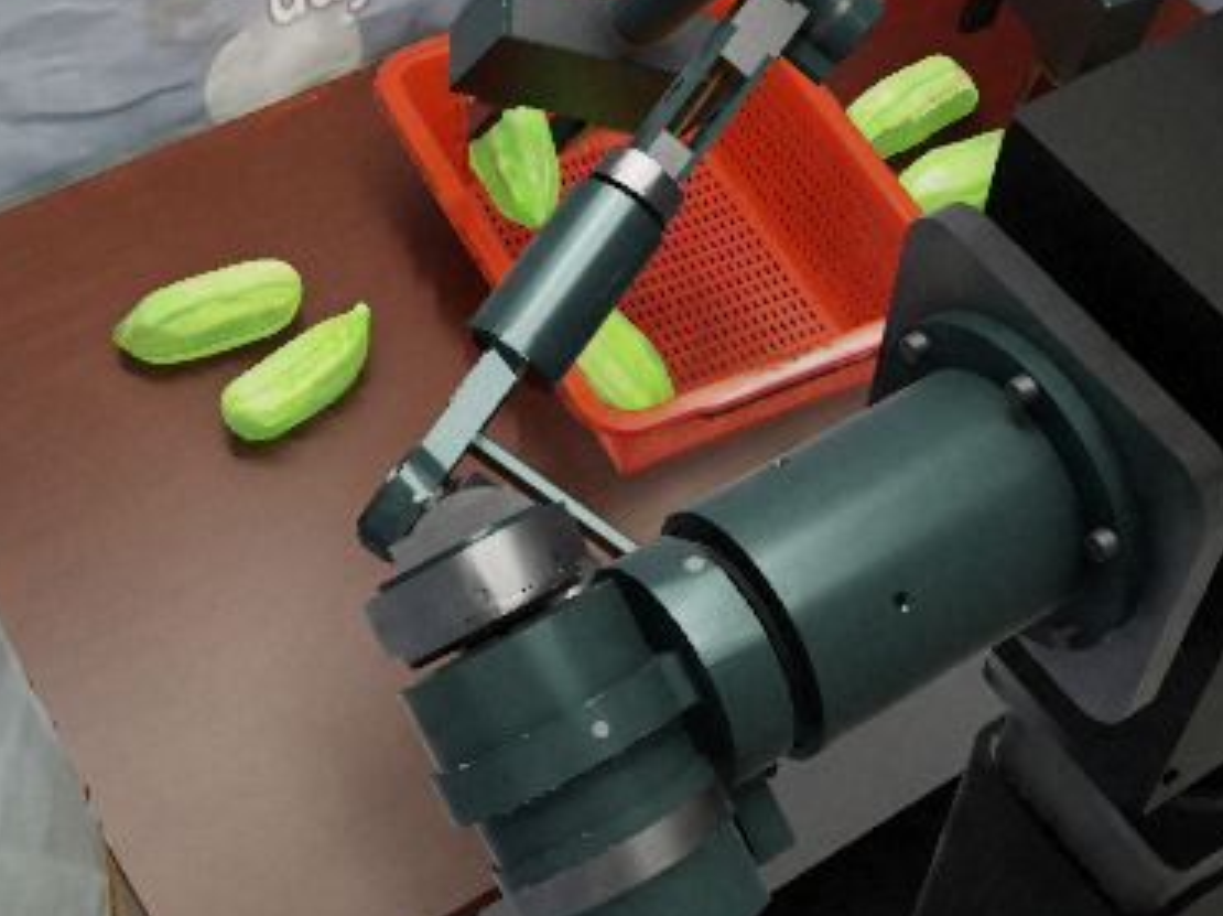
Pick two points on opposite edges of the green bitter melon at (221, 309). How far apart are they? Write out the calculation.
Physical span ≈ 11.9 cm
Opposite edges: (119, 343), (300, 283)
Span in pixels = √((300 − 119)² + (343 − 283)²) = 191 px
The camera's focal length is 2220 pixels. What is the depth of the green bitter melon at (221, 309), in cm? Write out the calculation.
Distance = focal length × physical span ÷ span in pixels = 2220 × 11.9 ÷ 191 = 138.3 cm
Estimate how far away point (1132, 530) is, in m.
0.734
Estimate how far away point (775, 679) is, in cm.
70.1
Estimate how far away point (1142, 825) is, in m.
1.082
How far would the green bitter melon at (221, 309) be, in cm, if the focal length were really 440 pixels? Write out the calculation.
Distance = focal length × physical span ÷ span in pixels = 440 × 11.9 ÷ 191 = 27.4 cm
